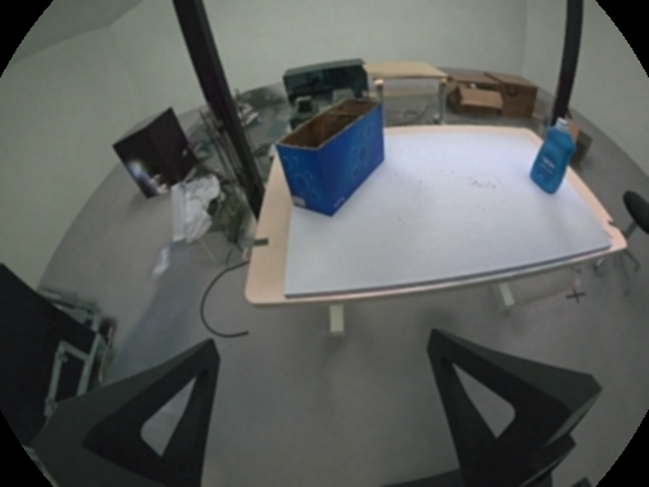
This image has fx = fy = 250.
Estimate depth: point column 346, row 110. In centimetres, please. Answer in a sentence.
=> Point column 346, row 110 sits about 55.9 cm away.
please estimate depth for the blue plastic bottle at column 557, row 142
In centimetres, please. Answer in a sentence.
=> The blue plastic bottle at column 557, row 142 sits about 36.1 cm away.
Find how much deeper point column 297, row 175 is than the open blue cardboard box at column 311, row 151 in this image. In centimetres, please. Answer in a sentence.
=> I'd say 6.9 cm.
How far away does point column 167, row 467 sit from the point where this was shot? In centimetres, please. Tell me briefly.
=> Looks like 4.6 cm.
If I drew a straight line from the open blue cardboard box at column 311, row 151 to the blue plastic bottle at column 557, row 142, how long would it be? In centimetres, please. Tell me briefly.
=> Straight line: 55.6 cm.
Depth reading at point column 205, row 436? In centimetres, please. Tell me briefly.
=> 7.4 cm from the camera.
Determine whether point column 322, row 159 is positioned at a distance of less than 30 cm from the camera. Yes or no?
=> no
